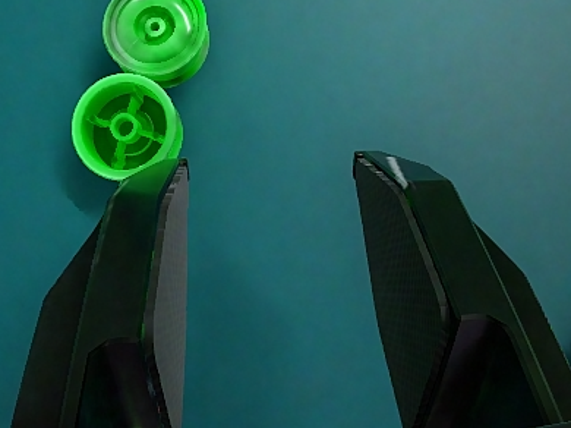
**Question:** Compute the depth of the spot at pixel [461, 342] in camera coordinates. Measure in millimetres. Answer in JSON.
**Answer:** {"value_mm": 62}

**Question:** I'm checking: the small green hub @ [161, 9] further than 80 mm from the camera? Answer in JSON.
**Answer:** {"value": true}

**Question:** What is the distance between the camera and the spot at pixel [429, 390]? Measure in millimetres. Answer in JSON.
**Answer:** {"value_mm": 69}

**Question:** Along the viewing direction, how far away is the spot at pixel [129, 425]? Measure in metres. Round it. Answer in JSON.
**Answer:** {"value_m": 0.07}

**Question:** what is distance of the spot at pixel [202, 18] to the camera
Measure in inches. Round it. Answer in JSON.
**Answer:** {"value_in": 5}

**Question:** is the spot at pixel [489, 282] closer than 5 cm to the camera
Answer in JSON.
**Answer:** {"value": false}

